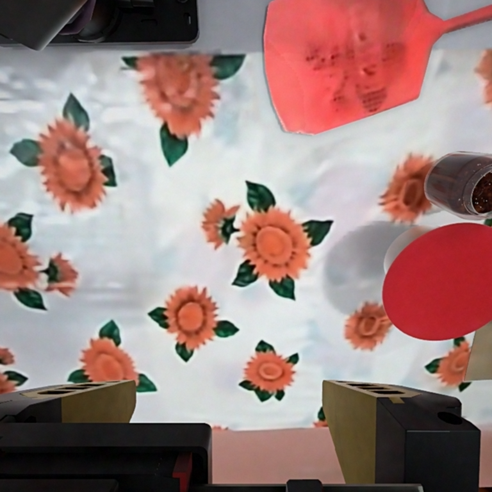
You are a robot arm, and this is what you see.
Relative to the TCP, is point 364,80 off to the right? True or false?
Answer:
True
how far should the hand go to the side and up or down to be in front of the red-lidded tub near 442,275
Report lengths in cm. Tell me briefly.
Answer:
20.7 centimetres right and 3.8 centimetres up, roughly.
Are the gripper fingertips closer than 35 centimetres to point 87,13? True or false?
Answer:
True
Tool frame: point 447,281's up/down offset from the tool axis? Report lengths in cm. Answer in a sentence.
Answer:
Shift 3.2 centimetres up to line up.
I'm aiming for point 447,281: left or right from here? Tell me briefly.
Answer:
Going by the photo, right.
In the robot's wrist image, does the tool tip move up or down to aim at point 364,80? Tell me briefly.
Answer:
Should be up.
